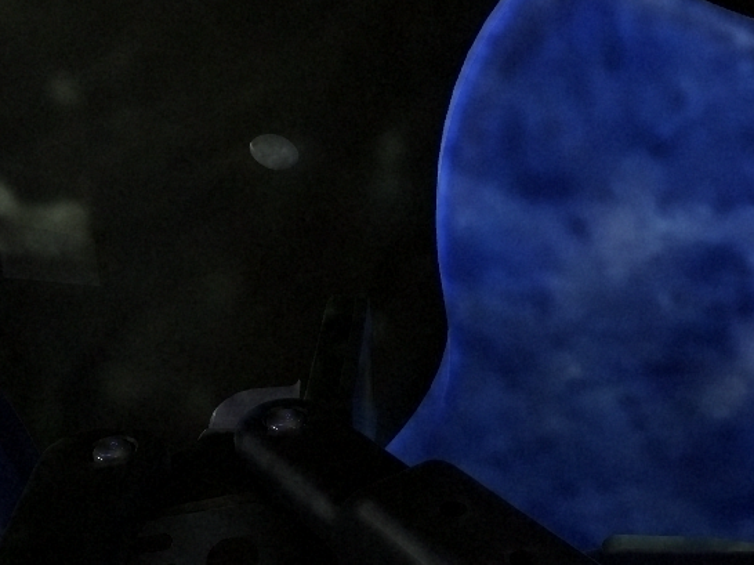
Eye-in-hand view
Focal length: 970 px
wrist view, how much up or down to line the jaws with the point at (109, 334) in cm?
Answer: 1.1 centimeters down
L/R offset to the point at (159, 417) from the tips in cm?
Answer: 8.7 centimeters to the left
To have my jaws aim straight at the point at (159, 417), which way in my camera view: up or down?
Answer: down
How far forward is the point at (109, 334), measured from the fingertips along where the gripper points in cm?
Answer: roughly 1.1 centimeters
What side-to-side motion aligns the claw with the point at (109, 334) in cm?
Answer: 9.5 centimeters to the left
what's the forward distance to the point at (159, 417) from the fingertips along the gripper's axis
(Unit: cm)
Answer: roughly 1.1 centimeters
